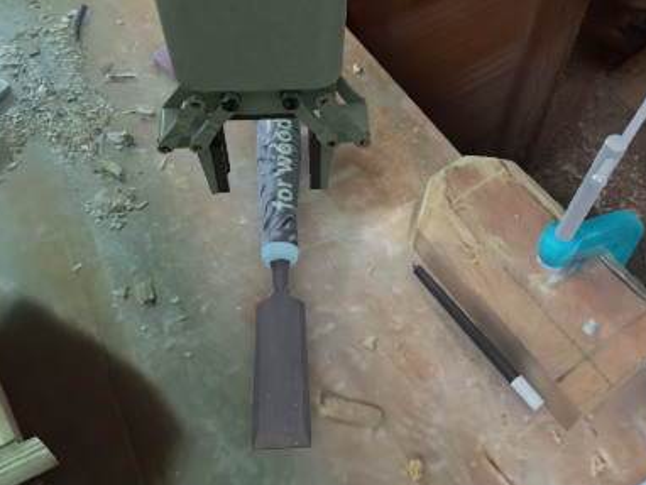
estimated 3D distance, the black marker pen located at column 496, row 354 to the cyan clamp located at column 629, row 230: 0.126m.
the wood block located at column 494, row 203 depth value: 0.545m.
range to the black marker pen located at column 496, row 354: 0.514m.
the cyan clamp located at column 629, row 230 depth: 0.521m.
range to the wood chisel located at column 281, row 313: 0.526m.
